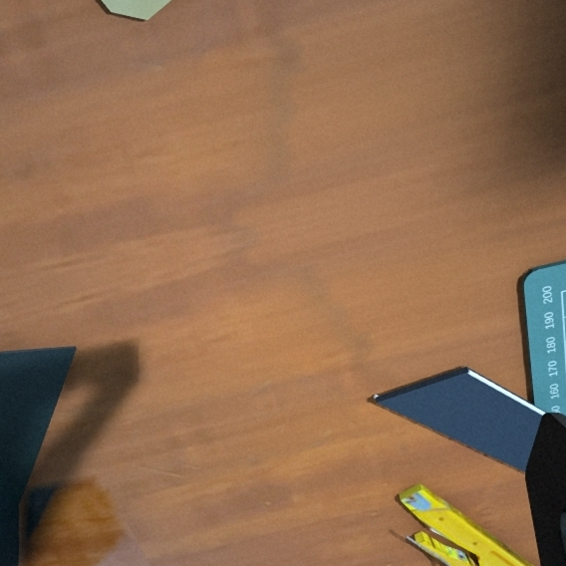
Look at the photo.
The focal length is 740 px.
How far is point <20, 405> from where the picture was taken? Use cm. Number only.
25
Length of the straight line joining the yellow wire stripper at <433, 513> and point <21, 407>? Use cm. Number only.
16
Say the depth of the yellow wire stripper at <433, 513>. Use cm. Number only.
28
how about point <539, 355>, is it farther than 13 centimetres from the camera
yep
